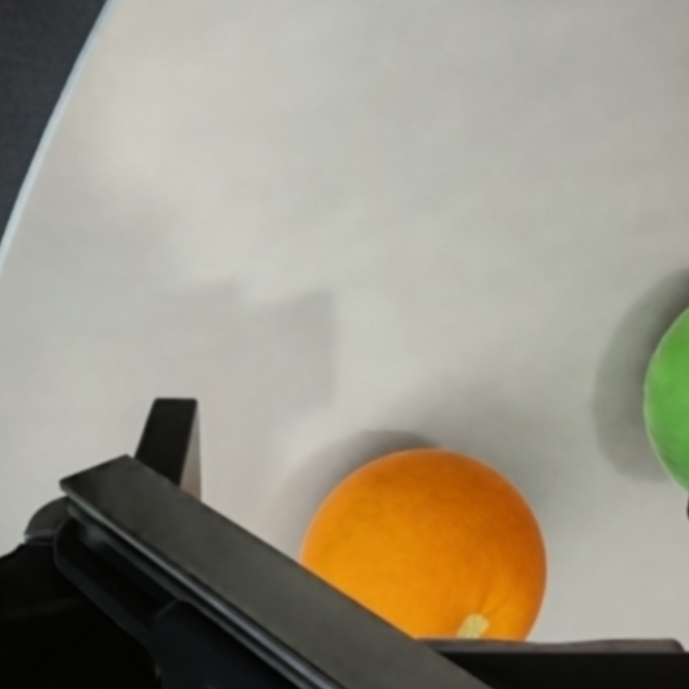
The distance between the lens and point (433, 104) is 26.9 centimetres.
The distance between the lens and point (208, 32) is 23.9 centimetres.
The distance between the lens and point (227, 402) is 26.9 centimetres.
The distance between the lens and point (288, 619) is 8.5 centimetres.
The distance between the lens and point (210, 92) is 24.3 centimetres.
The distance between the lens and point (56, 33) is 93.8 centimetres.
